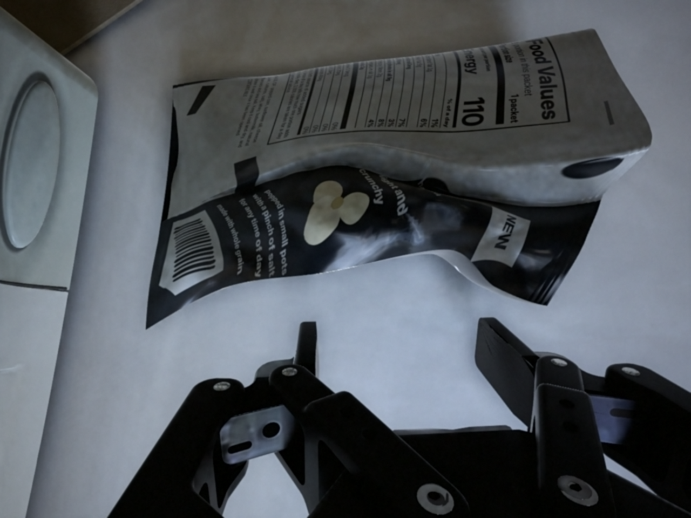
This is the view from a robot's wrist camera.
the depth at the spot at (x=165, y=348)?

About 18.7 centimetres

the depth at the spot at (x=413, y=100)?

About 14.2 centimetres

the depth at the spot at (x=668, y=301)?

About 17.8 centimetres

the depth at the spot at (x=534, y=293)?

About 13.3 centimetres

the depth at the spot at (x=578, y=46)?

About 13.9 centimetres

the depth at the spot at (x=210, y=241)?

About 14.2 centimetres

